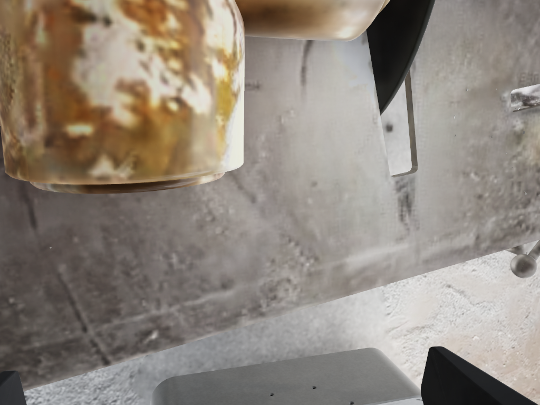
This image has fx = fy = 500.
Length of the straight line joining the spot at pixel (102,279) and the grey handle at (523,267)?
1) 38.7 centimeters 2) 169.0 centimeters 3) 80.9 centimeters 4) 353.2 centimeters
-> 1
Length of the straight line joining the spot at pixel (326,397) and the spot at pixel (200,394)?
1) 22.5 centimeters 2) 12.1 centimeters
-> 1
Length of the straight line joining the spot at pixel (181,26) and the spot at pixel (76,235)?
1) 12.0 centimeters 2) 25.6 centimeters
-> 1
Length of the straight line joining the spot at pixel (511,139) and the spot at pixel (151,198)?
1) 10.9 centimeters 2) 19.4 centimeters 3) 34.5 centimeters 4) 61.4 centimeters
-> 2
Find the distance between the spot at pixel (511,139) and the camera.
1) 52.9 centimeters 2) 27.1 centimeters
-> 2
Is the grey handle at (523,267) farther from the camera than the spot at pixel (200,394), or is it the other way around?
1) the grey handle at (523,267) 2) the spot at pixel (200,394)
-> 2
